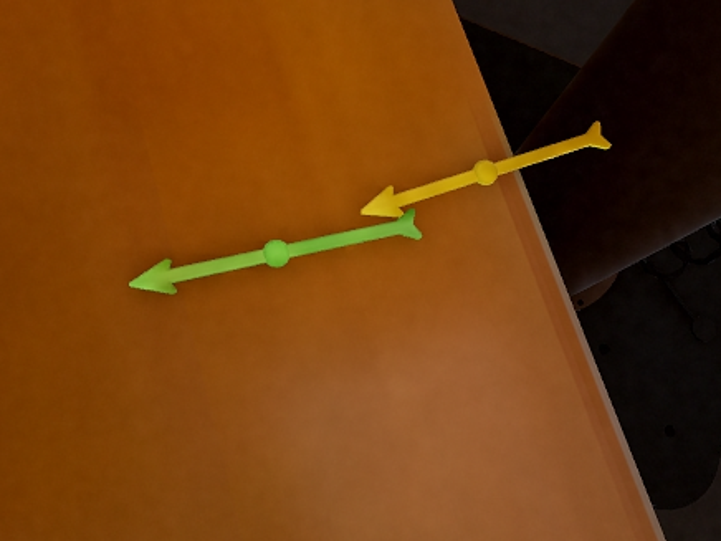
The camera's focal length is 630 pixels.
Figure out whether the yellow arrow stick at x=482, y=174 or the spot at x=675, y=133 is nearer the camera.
yellow arrow stick at x=482, y=174
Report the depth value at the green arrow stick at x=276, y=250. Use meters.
0.211
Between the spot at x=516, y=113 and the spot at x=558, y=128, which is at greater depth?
spot at x=516, y=113
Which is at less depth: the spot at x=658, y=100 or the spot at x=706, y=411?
spot at x=658, y=100
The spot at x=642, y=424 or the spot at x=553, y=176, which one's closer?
spot at x=553, y=176
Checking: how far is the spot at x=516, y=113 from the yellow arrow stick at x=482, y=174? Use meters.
0.580
